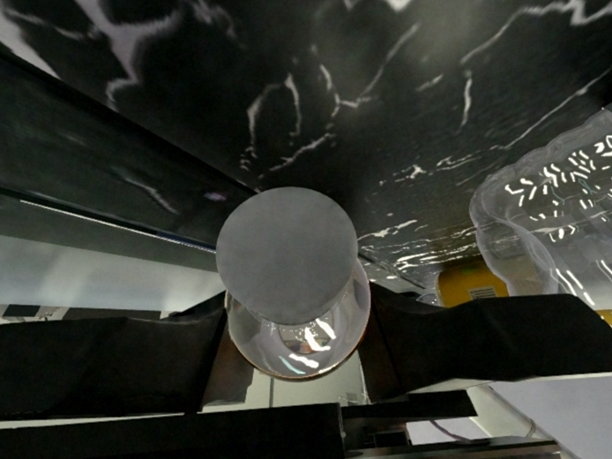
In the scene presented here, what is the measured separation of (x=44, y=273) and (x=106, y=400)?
24.9cm

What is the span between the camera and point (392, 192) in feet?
0.281

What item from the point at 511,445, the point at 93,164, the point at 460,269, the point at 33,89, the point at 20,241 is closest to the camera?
the point at 511,445

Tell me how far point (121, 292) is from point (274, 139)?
0.323m

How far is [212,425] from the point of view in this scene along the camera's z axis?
0.024 m

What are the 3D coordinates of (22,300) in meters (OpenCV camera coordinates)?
(-0.403, 0.105, 0.308)

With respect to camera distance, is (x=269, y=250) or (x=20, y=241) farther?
(x=20, y=241)

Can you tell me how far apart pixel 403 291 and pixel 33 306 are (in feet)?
2.001

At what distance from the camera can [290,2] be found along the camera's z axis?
37 mm

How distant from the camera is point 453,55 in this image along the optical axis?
0.043 m

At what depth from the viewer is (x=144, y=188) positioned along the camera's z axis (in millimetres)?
88

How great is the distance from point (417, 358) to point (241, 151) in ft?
0.276

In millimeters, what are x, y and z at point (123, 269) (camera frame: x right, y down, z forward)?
(-155, 35, 180)

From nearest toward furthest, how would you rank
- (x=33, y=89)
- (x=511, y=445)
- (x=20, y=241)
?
1. (x=511, y=445)
2. (x=33, y=89)
3. (x=20, y=241)

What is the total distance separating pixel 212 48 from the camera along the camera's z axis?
0.044 m

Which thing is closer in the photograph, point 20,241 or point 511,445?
point 511,445

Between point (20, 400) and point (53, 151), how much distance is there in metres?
0.079

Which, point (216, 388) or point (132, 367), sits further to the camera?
point (216, 388)

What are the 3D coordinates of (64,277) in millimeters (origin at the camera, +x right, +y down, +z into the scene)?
(-224, 46, 199)

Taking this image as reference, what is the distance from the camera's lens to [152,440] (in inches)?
0.91

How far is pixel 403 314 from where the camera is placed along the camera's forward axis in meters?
0.060

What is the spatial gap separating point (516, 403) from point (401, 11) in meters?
0.806

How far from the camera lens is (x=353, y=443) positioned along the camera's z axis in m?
0.055
